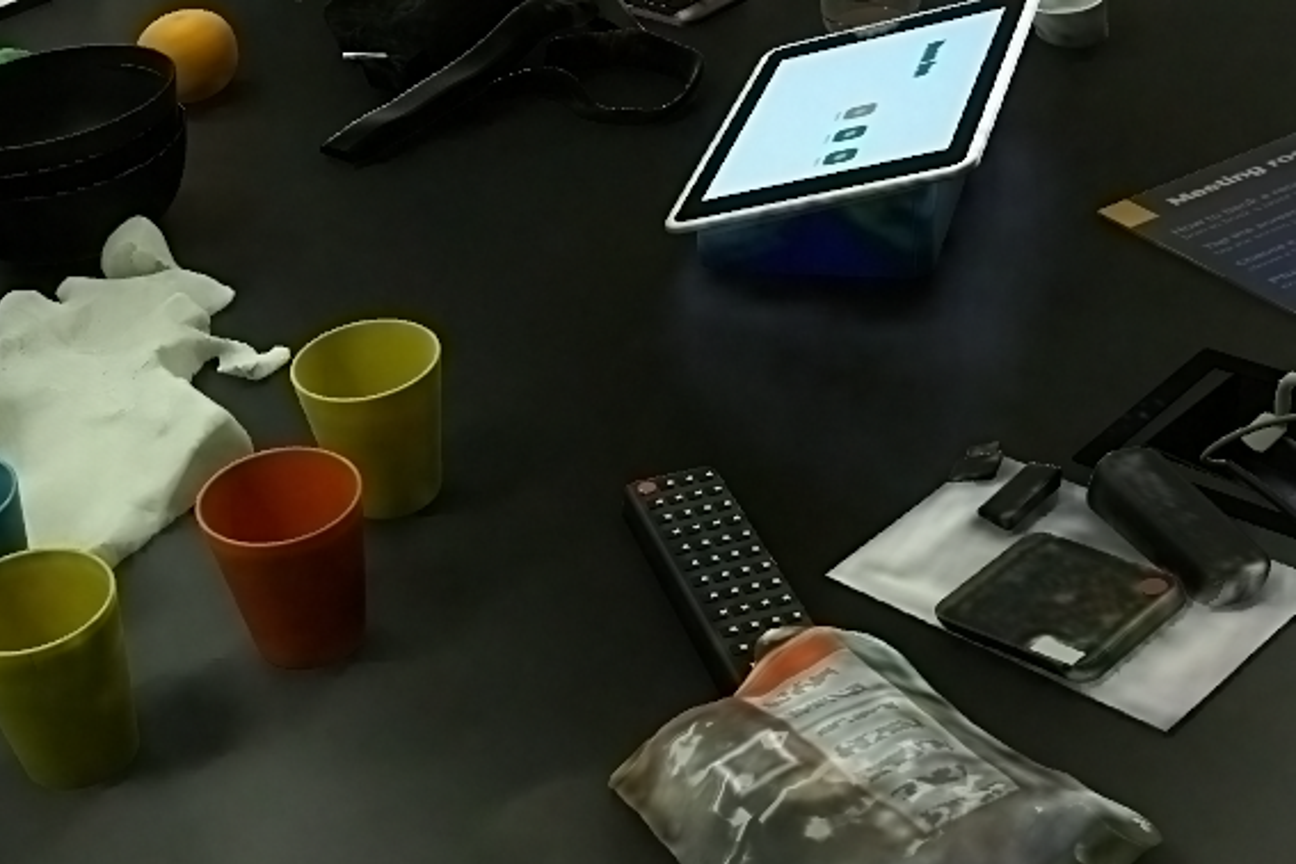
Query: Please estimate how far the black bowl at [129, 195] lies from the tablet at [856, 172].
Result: 46.1 cm.
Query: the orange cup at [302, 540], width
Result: 7.0 cm.
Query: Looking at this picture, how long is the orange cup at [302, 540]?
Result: 10.6 cm.
